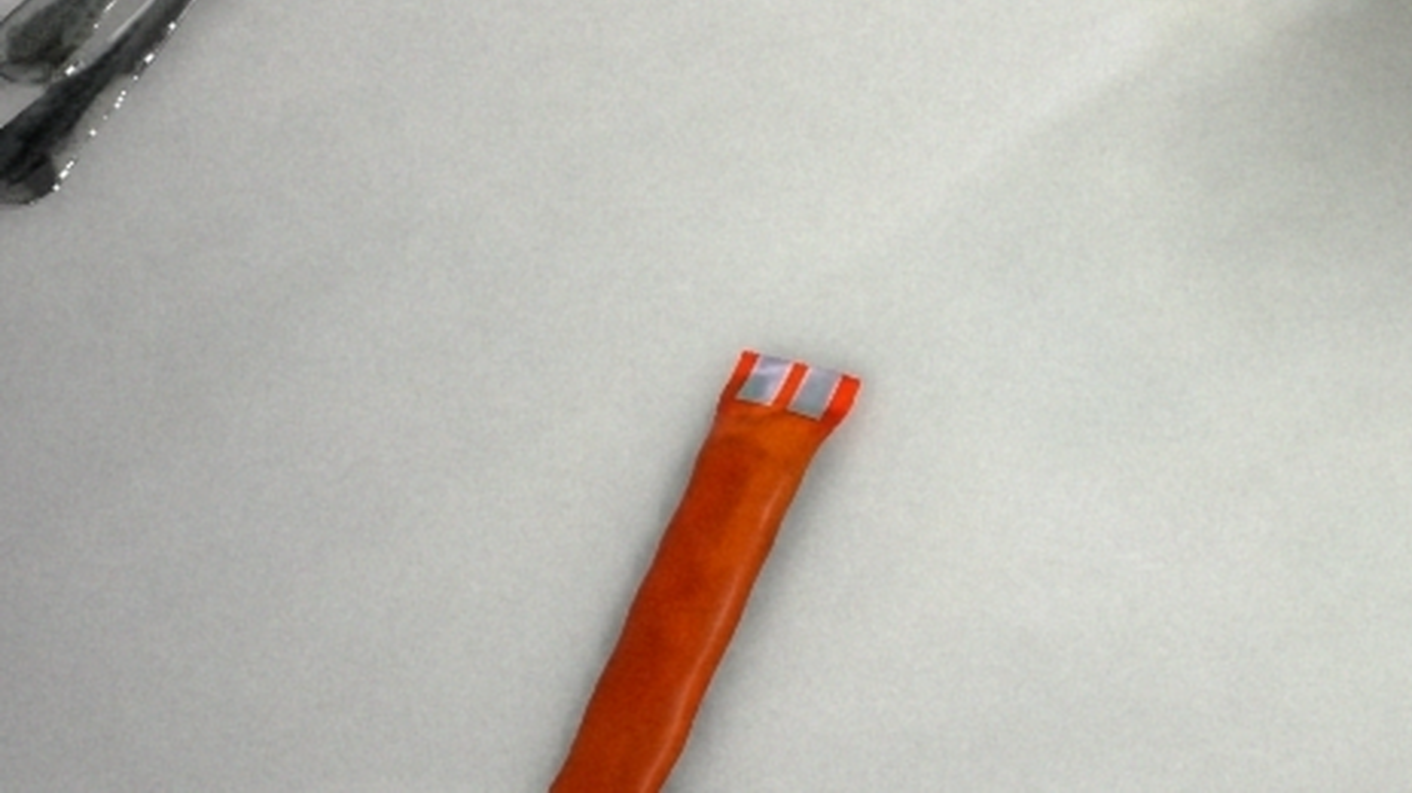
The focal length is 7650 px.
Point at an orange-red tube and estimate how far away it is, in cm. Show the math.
Pixel: (617, 754)
Endpoints: (652, 560), (746, 606)
Size in pixels = √((746 - 652)² + (606 - 560)²) = 105 px
Physical size ≈ 2.2 cm
Distance from the camera = focal length × physical size / size in pixels = 7650 × 2.2 / 105 = 160.3 cm
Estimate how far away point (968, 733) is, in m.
1.54
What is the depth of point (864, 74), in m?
1.65
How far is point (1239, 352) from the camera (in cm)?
160.2
